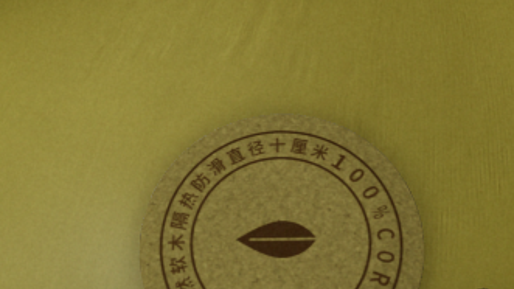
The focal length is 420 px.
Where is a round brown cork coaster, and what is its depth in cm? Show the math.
Position in the image: (312, 222)
Endpoints: (140, 251), (423, 251)
Size in pixels = 423 - 140 = 283 px
Real size ≈ 9.8 cm
Depth = focal length · real size / size in pixels = 420 · 9.8 / 283 = 14.5 cm
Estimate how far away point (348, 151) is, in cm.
15.3
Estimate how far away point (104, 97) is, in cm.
17.0
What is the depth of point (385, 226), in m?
0.141
